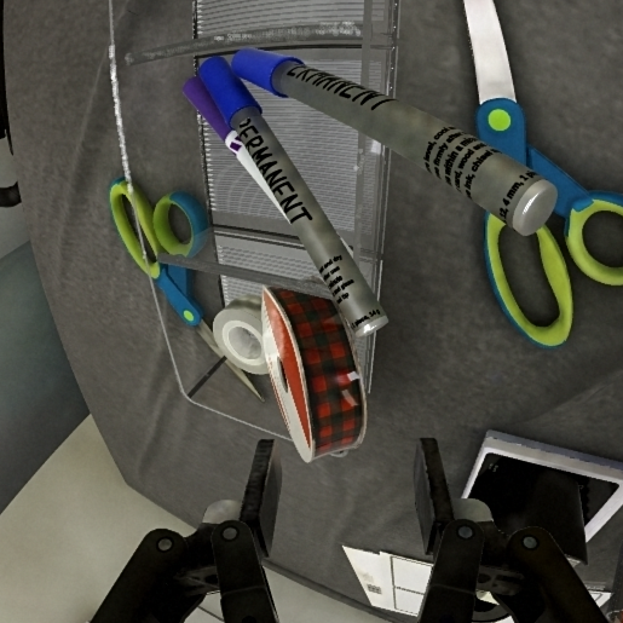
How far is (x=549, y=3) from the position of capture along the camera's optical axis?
117 mm

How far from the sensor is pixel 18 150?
0.31m

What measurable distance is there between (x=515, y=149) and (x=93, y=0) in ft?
0.93

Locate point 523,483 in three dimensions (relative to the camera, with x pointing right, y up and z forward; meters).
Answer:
(0.141, -0.112, 0.229)

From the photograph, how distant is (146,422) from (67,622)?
1.456ft

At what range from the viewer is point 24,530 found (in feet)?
1.92

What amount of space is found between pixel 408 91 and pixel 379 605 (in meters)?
0.66

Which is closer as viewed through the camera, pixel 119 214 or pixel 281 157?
pixel 281 157

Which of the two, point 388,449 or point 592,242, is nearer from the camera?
point 592,242

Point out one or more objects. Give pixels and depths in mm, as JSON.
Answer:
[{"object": "permanent marker", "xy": [283, 174], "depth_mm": 163}, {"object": "plaid ribbon spool", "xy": [326, 345], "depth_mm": 178}]

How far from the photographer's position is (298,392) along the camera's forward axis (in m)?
0.19

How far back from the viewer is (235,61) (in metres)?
0.17

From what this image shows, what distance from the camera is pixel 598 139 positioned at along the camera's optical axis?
13.8 centimetres

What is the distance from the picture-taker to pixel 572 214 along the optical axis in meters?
0.15

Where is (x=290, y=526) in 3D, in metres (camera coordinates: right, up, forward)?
(-0.030, -0.270, 0.465)

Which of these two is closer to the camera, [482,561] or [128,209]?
[482,561]

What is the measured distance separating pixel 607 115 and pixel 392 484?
31.5 cm

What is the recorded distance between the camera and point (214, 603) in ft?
1.84
